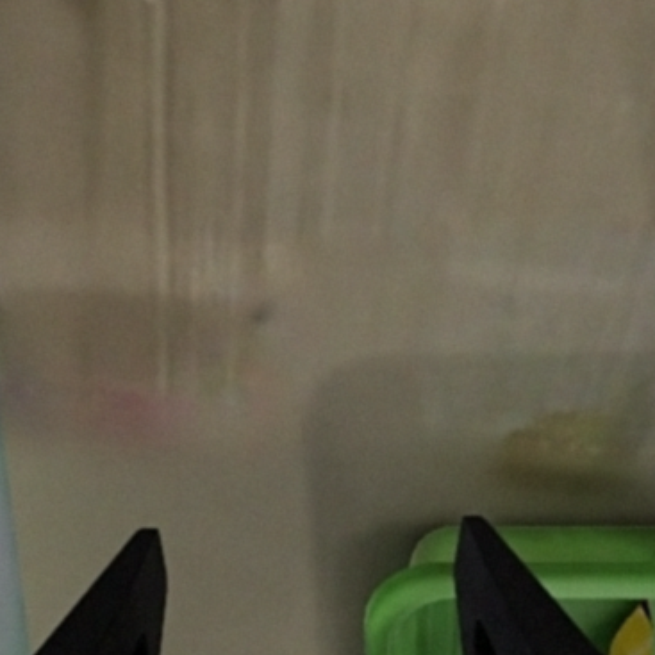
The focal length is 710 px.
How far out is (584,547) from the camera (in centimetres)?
25.7

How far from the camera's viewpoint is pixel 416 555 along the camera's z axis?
26.8 centimetres

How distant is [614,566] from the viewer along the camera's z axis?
8.89 inches

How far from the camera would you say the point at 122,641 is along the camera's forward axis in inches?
3.52

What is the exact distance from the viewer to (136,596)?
96mm

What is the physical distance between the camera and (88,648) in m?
0.080

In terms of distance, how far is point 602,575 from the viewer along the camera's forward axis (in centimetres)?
22.3

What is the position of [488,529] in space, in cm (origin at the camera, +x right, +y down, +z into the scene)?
(2.4, 3.0, 10.4)

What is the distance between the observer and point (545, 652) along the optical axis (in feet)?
0.252

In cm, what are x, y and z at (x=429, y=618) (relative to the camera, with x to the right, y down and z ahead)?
(4.3, 12.4, 29.8)

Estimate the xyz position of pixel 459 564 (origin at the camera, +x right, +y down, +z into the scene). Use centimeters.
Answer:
(2.1, 3.8, 11.2)

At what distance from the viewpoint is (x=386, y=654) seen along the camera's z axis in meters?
0.239
